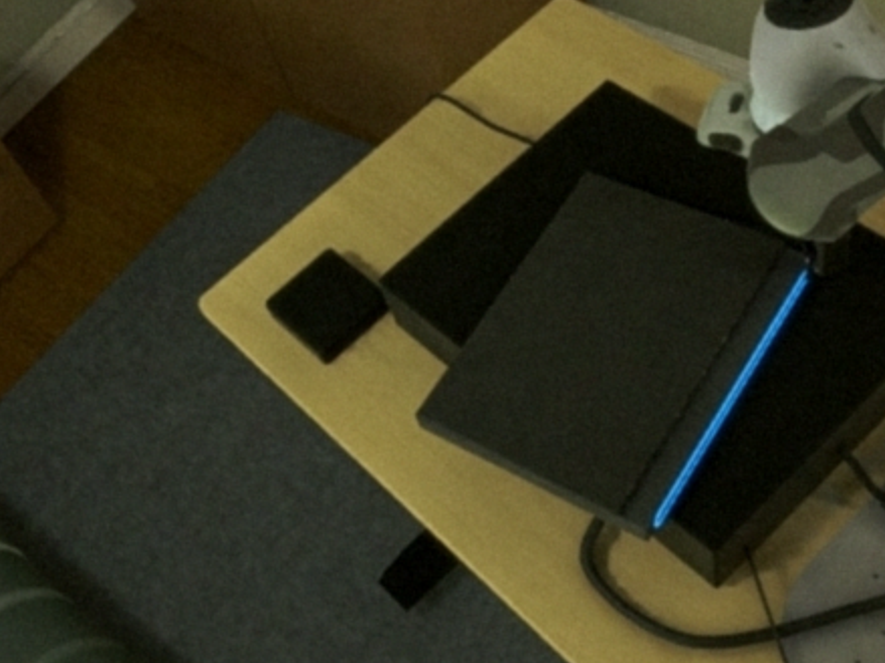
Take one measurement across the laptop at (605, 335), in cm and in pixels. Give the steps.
Physical span ~ 26.3 cm
Opposite edges: (510, 278), (727, 409)
Apparent span = sqrt((727 - 510)**2 + (409 - 278)**2) = 253 px
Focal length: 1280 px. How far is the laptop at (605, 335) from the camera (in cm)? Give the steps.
Distance from the camera = focal length * physical span / apparent span = 1280 * 26.3 / 253 = 133.1 cm
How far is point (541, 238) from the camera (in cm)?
137.6
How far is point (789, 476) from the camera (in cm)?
118.7
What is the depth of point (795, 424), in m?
1.212
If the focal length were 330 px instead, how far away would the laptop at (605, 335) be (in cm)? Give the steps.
Distance from the camera = focal length * physical span / apparent span = 330 * 26.3 / 253 = 34.3 cm
